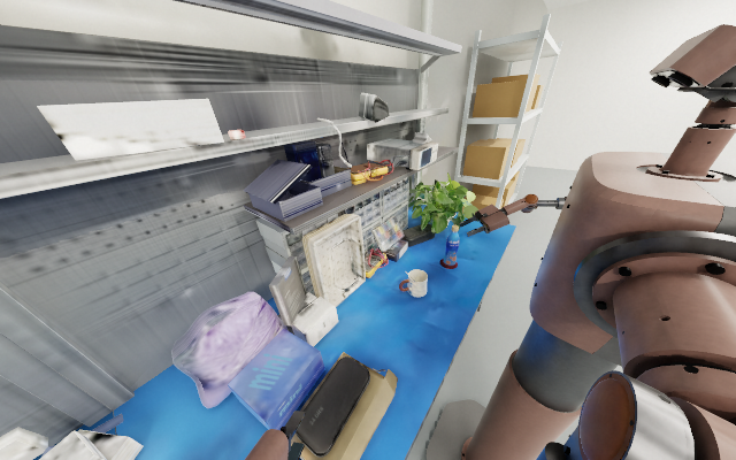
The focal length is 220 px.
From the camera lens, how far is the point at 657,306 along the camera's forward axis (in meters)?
0.21

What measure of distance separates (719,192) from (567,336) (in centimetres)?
28.5

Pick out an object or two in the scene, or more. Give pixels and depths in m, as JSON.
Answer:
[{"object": "parts cabinet", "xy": [403, 214], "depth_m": 1.364}, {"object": "small white box", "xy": [322, 311], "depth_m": 0.801}, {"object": "white rectangular panel", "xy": [109, 139], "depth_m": 0.397}, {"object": "purple bag", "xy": [224, 350], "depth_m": 0.589}, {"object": "blue box", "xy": [274, 386], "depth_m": 0.582}, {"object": "white tray", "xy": [336, 258], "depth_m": 0.953}]

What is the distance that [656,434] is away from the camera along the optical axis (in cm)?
12.9

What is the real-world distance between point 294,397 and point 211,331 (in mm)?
288

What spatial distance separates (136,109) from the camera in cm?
40.1

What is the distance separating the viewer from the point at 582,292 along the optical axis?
30.2 centimetres

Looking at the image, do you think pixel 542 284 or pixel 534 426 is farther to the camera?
pixel 534 426

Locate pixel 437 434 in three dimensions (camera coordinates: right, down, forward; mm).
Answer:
(357, 1047, 1120)

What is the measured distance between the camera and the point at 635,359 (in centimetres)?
19.3

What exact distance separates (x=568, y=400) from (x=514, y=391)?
0.413ft

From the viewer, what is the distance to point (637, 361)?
19.3 centimetres

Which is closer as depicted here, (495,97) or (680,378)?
(680,378)

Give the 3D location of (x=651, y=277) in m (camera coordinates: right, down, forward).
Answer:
(0.310, 0.052, 0.238)

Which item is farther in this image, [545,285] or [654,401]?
[545,285]

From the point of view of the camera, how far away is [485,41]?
1877 millimetres

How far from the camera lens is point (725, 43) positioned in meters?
0.23

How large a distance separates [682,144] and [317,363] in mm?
872
